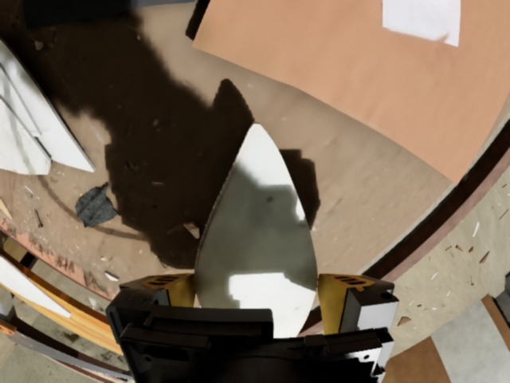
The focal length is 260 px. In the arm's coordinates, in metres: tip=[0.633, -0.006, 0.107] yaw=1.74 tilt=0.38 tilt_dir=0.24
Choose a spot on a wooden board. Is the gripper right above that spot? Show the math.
Wooden board: pixel (92, 322)
Spot straight below the gripper: (255, 246)
Offset right in the picture ~ -0.217 m
Offset up in the picture ~ -0.135 m
Picture right, in the arm's axes = (cos(yaw), sin(yaw)) = (cos(1.74), sin(1.74)) = (-0.168, 0.986)
Picture up, in the arm's axes = (-sin(yaw), cos(yaw)) = (-0.986, -0.168)
Move = offset right * picture right + offset up * picture up = -0.217 * (-0.168, 0.986) + (-0.135) * (-0.986, -0.168) = (0.170, -0.191) m
Goal = tip + move = (0.633, -0.006) + (0.170, -0.191) = (0.803, -0.197) m
Length of the move = sqrt(0.170**2 + (-0.191)**2) = 0.256 m
Lined up (within 0.02 m)? 0.256 >= 0.02, so no
